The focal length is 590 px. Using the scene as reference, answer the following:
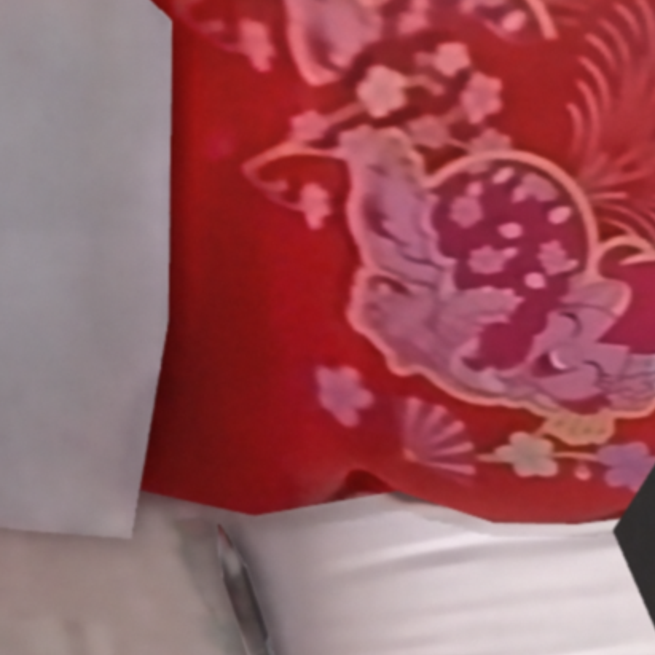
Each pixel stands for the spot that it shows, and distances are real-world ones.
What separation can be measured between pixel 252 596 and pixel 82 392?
0.347ft

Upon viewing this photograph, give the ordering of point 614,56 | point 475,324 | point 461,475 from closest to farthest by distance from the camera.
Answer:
point 614,56
point 475,324
point 461,475

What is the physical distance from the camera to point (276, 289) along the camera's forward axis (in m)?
0.200

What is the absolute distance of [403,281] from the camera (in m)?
0.193

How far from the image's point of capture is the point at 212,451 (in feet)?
0.739

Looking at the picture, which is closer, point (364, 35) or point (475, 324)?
point (364, 35)

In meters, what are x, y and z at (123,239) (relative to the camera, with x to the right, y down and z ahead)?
(-0.066, -0.029, 0.190)

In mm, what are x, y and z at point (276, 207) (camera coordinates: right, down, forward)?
(-17, -39, 191)

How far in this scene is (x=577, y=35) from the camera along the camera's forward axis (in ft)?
0.540

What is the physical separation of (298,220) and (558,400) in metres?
0.105

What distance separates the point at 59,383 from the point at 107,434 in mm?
25

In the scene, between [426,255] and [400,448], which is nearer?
[426,255]

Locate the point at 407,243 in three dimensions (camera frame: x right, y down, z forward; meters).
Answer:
(0.026, -0.027, 0.189)

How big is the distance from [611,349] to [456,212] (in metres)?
0.067

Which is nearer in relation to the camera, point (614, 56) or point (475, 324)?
point (614, 56)

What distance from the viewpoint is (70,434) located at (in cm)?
22.0

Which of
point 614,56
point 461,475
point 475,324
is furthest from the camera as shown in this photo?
point 461,475

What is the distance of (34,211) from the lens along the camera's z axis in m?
0.192

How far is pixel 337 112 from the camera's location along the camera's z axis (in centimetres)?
17.9

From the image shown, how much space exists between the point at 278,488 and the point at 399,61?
155 millimetres

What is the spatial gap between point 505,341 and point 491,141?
0.064 meters

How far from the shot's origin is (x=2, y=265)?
0.201m

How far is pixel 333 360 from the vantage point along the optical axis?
206 millimetres
